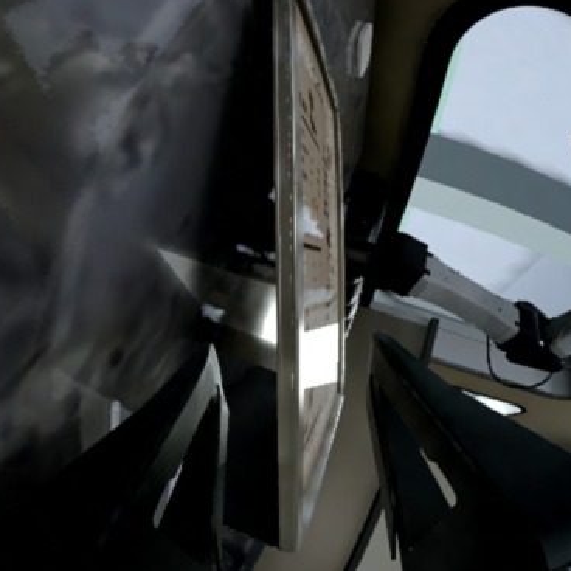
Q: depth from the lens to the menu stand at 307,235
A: 177 mm
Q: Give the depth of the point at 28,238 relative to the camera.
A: 75 mm
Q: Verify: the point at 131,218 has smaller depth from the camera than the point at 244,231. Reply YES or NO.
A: YES
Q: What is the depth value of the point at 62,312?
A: 94 mm
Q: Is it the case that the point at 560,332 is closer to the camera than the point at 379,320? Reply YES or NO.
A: YES
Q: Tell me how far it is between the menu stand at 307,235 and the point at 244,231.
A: 59 mm
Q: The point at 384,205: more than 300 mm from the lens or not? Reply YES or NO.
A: YES
